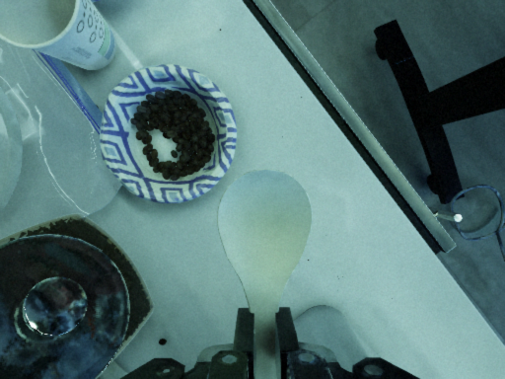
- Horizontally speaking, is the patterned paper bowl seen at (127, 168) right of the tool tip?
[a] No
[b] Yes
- [a]
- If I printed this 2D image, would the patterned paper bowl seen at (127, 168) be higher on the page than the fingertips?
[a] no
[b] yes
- [b]
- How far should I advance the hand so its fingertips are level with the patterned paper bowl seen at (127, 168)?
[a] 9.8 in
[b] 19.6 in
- [a]
